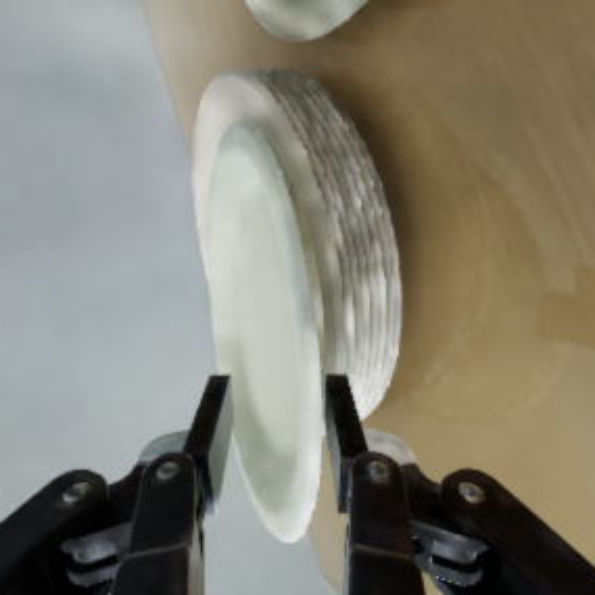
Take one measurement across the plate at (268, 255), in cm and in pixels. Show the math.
Actual span: about 18.5 cm
Opposite edges: (238, 119), (291, 542)
Span in the image = sqrt((291 - 238)^2 + (542 - 119)^2) = 426 px
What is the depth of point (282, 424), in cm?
20.4
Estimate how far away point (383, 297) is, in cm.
14.7
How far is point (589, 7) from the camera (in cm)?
8.8
